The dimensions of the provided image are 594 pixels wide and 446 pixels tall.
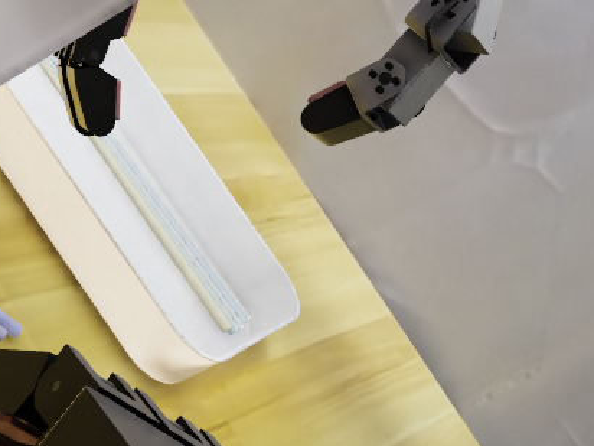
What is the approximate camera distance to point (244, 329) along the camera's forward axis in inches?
46.90

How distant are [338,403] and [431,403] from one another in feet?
0.54

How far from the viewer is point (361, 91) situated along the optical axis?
76.3 centimetres

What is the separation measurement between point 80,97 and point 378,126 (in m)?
0.14

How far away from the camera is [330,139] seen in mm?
784

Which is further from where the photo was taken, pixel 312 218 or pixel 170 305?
pixel 312 218

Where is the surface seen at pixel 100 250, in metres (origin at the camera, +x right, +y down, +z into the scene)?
(-0.120, 0.017, 1.033)

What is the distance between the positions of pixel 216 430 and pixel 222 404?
0.098 feet

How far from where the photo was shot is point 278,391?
1.18m

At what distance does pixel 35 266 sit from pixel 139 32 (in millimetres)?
393

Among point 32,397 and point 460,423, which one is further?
point 460,423

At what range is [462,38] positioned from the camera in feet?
2.51

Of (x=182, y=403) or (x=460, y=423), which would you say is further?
(x=460, y=423)

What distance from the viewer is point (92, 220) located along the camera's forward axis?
1.03 meters

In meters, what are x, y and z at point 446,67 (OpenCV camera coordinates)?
(0.068, -0.071, 0.773)

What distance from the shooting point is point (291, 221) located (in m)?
1.39

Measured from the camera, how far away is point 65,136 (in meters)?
1.15
